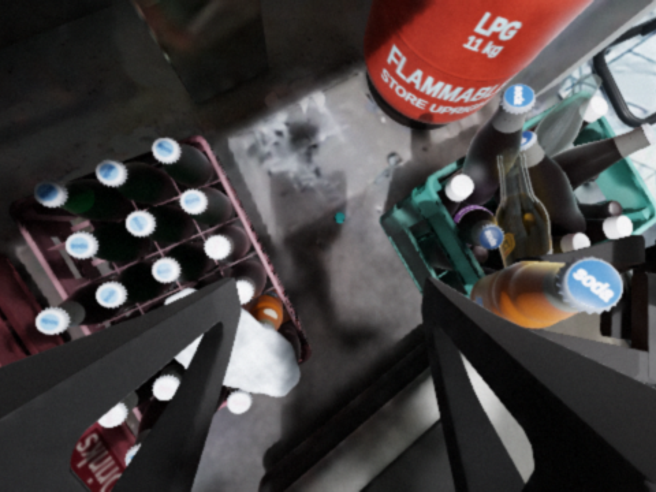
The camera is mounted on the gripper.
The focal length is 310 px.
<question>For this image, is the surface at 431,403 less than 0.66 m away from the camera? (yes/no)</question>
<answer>yes</answer>
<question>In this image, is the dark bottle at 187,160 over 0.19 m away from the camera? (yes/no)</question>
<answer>yes</answer>
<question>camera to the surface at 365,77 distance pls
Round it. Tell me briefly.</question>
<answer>It's 0.69 m away.</answer>
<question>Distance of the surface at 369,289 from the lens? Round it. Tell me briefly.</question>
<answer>0.64 m or so.</answer>
